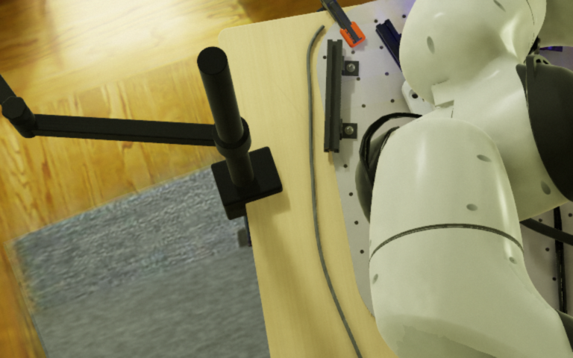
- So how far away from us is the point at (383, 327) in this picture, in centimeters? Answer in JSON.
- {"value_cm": 80.2}
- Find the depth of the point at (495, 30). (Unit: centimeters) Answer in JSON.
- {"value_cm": 94.5}
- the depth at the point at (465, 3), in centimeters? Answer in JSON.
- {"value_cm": 95.3}
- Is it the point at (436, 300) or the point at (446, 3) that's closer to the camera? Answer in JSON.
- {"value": "point at (436, 300)"}
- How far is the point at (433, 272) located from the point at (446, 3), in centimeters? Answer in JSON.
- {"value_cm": 27.7}
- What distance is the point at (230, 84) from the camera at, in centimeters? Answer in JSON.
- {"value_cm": 114.2}
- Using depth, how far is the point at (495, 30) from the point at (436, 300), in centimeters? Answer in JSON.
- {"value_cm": 27.7}
